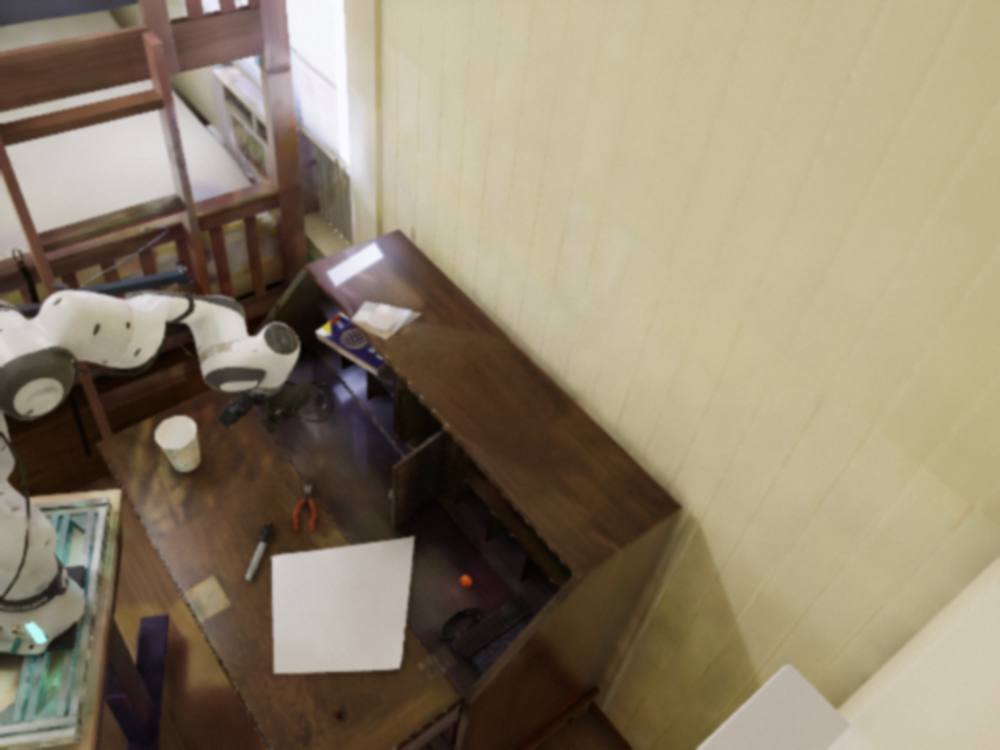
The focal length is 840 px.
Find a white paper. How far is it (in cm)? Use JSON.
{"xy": [317, 599], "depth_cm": 170.9}
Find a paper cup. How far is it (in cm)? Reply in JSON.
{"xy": [183, 457], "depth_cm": 182.9}
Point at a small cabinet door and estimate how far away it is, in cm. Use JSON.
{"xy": [413, 485], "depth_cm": 177.2}
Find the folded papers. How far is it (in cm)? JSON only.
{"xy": [372, 319], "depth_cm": 188.6}
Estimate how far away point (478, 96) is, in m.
1.660
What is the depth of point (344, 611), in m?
1.695
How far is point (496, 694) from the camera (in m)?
1.651
